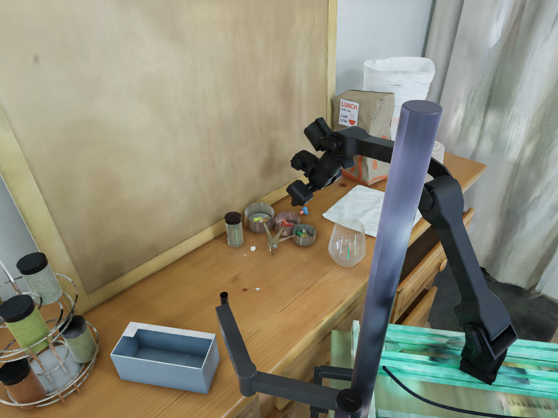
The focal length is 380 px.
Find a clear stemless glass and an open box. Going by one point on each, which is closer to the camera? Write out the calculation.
Clear stemless glass: pixel (345, 239), depth ≈ 86.9 cm
Open box: pixel (180, 362), depth ≈ 72.2 cm
Compare the depths: 72.2 < 86.9
Answer: open box
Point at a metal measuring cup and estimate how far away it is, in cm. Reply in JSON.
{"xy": [279, 217], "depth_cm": 107.5}
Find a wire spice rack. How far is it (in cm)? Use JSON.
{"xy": [57, 379], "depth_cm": 69.4}
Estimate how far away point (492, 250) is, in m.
2.029
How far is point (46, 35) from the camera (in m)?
0.606
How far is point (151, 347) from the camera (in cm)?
74.5
